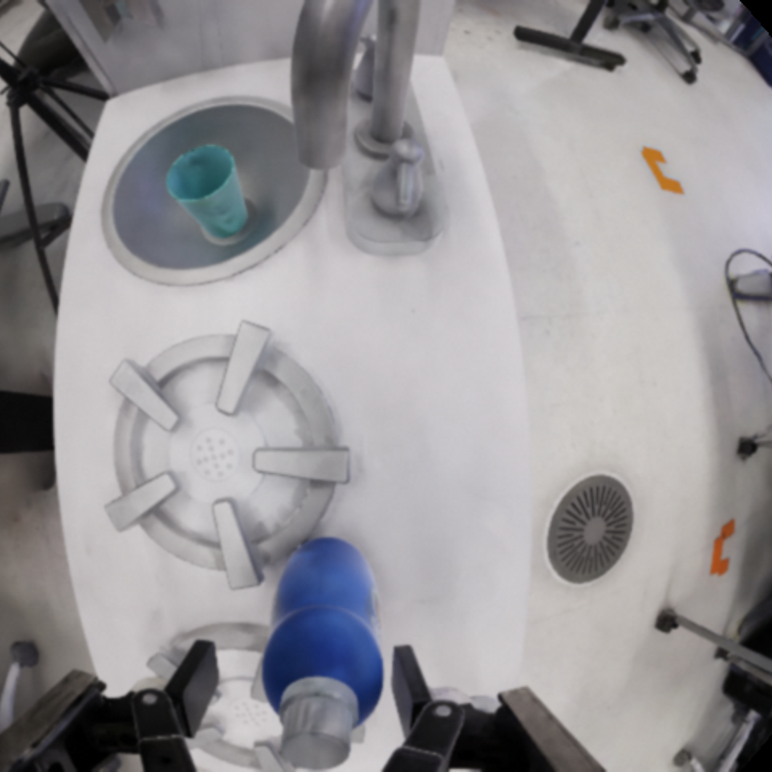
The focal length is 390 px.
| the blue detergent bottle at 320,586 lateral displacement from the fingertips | 0.7 centimetres right |
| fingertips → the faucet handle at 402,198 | 19.6 centimetres |
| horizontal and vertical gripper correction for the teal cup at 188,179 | 9.3 centimetres left; 26.8 centimetres up |
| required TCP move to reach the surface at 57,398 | 17.3 centimetres left; 10.6 centimetres up; 7.9 centimetres forward |
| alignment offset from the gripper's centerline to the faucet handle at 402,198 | 4.3 centimetres right; 19.1 centimetres up |
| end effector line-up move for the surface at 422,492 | 6.1 centimetres right; 5.5 centimetres up |
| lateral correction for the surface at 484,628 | right |
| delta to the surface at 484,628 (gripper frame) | 10.5 centimetres right; 3.6 centimetres down; 6.9 centimetres forward |
